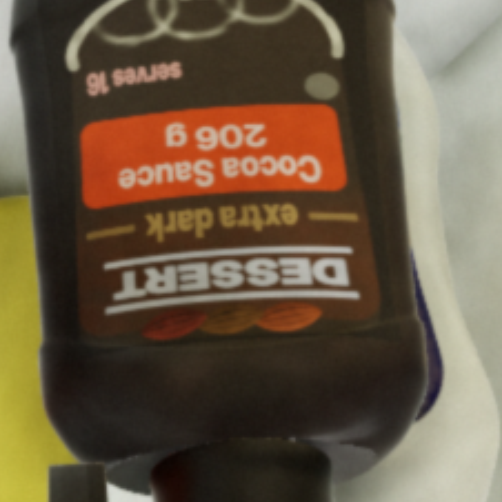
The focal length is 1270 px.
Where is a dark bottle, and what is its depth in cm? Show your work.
Location: (260, 260)
Opposite edges: (31, 222), (406, 188)
Size in the image = sqrt((406 - 31)^2 + (222 - 188)^2) = 377 px
Actual size: about 7.1 cm
Distance from the camera = focal length * actual size / size in the image = 1270 * 7.1 / 377 = 23.9 cm
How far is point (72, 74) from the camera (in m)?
0.26
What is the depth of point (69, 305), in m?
0.23
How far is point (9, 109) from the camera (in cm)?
34.4
